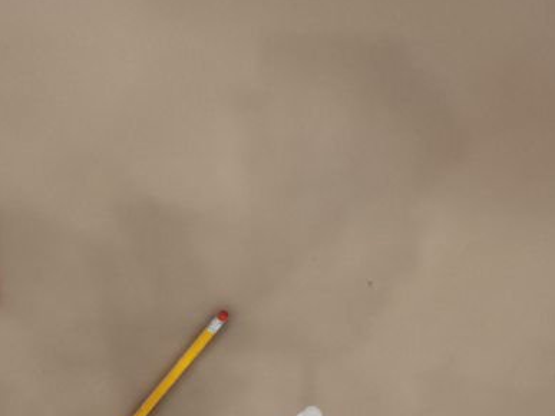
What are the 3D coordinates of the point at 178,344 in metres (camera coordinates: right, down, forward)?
(-0.073, 0.103, 0.230)

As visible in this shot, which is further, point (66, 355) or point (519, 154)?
point (66, 355)

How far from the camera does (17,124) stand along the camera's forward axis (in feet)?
0.639

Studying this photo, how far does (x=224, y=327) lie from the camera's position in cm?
22.3

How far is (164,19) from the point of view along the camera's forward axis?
0.175 metres

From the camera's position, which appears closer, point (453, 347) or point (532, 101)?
point (532, 101)

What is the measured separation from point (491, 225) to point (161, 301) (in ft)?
0.759

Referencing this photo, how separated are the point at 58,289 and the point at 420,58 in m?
0.279

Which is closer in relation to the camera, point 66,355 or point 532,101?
point 532,101

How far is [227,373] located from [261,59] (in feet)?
0.727

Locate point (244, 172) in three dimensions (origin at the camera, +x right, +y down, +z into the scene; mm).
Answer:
(-20, -21, 193)

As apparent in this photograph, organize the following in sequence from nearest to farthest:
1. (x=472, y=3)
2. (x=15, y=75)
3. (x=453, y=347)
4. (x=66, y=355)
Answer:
(x=472, y=3) < (x=15, y=75) < (x=453, y=347) < (x=66, y=355)

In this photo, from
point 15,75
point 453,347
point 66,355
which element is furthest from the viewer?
point 66,355

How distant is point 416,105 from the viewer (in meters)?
0.176

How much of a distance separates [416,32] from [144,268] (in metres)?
0.222

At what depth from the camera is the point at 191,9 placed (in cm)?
17.2

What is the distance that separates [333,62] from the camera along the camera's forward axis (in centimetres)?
17.4

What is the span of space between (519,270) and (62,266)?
1.031 ft

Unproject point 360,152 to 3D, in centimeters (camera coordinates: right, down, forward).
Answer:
(5.1, -3.3, 18.5)

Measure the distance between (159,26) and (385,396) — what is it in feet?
0.970

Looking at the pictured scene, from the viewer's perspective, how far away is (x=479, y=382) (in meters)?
0.223

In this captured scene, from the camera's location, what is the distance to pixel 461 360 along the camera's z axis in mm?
219

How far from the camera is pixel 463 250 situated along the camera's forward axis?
0.197 metres
